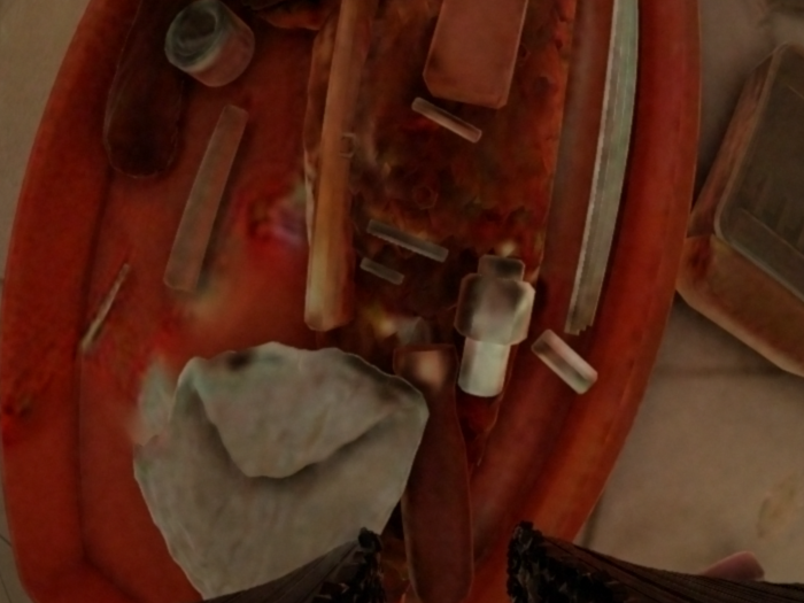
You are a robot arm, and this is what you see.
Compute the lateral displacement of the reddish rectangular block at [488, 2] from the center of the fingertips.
Right 1.3 centimetres.

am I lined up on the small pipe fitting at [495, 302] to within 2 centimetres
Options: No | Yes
No

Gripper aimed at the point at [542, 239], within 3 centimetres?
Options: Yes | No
No

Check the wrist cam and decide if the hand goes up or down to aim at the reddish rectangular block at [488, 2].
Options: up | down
up

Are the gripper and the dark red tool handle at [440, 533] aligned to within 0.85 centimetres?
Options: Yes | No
No

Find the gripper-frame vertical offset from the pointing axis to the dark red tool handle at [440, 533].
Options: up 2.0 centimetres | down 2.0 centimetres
down 2.0 centimetres

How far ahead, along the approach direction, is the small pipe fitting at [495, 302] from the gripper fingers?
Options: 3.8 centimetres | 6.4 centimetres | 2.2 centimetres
3.8 centimetres

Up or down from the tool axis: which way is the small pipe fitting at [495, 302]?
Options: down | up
up

